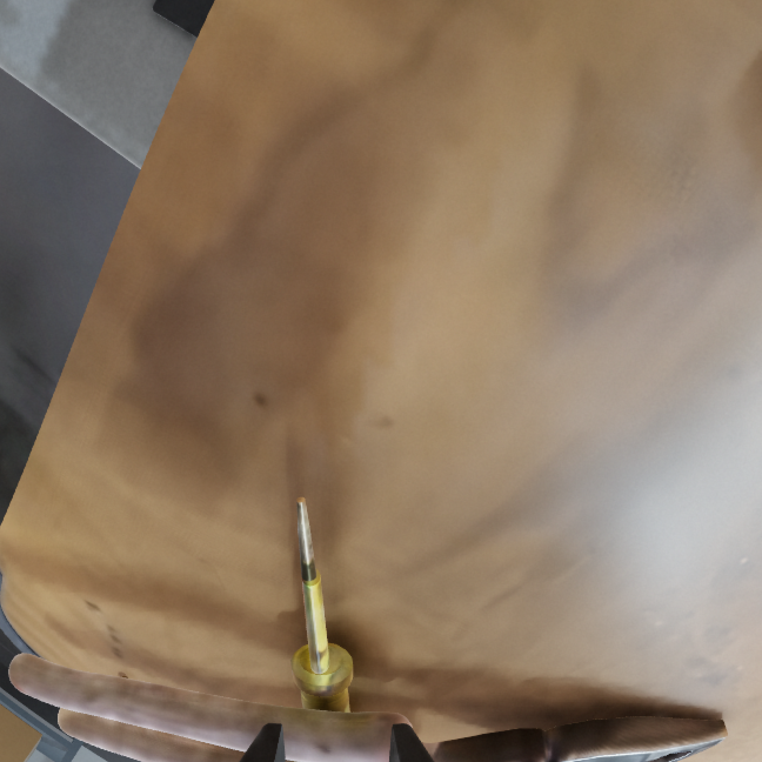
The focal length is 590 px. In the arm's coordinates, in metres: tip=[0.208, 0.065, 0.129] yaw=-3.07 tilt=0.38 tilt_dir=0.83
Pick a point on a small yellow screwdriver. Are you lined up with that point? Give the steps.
Small yellow screwdriver: at (333, 675)
Where the gripper would land: (383, 604)
Gap right in the image ≈ -0.009 m
Gap up in the image ≈ -0.018 m
Image right, in the arm's axes = (cos(yaw), sin(yaw)) = (cos(-3.07), sin(-3.07)) = (-0.997, -0.072)
Image up, in the arm's axes = (-sin(yaw), cos(yaw)) = (0.072, -0.997)
Move = gap right × image right + gap up × image up = -0.009 × (-0.997, -0.072) + (-0.018) × (0.072, -0.997) = (0.008, 0.019) m
Target = tip + move = (0.208, 0.065) + (0.008, 0.019) = (0.216, 0.084) m
Distance to move = √(0.008² + 0.019²) = 0.021 m
Lined up (within 0.02 m)? 0.021 ≥ 0.02, so no
